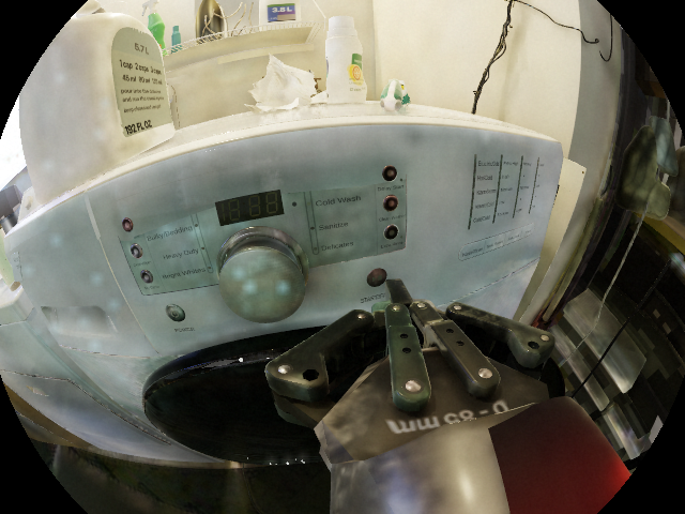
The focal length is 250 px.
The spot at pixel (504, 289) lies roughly 0.18 m from the fingertips.
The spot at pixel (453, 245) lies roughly 0.07 m from the fingertips.
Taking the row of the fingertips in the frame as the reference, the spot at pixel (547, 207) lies above it.
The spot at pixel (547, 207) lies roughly 0.23 m from the fingertips.
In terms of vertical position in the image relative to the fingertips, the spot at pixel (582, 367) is further down.
